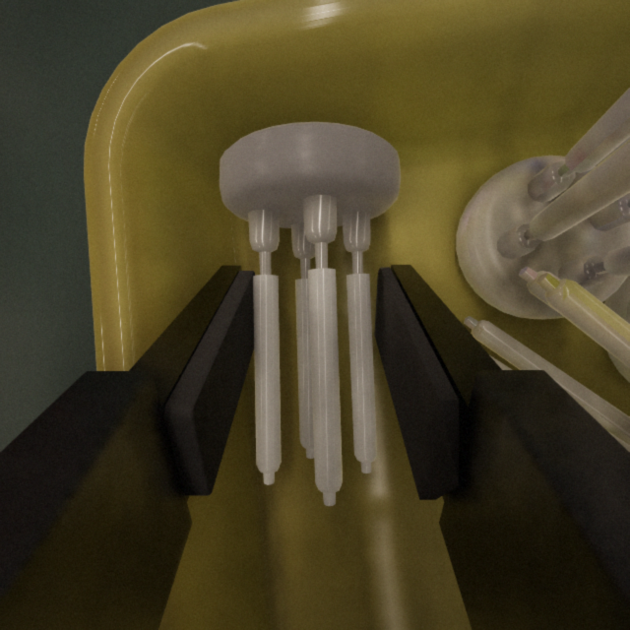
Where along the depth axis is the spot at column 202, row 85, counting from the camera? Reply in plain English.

Approximately 2.8 inches.

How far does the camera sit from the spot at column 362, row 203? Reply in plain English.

Roughly 2.6 inches.

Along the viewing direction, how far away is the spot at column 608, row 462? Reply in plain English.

The depth is 1.0 inches.

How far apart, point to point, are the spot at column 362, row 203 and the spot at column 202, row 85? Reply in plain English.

Around 1.6 inches.

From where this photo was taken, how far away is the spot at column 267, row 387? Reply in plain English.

It's 2.8 inches away.

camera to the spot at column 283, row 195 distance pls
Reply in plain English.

Somewhere near 2.4 inches.

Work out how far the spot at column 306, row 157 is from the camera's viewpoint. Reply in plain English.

Looks like 2.2 inches.

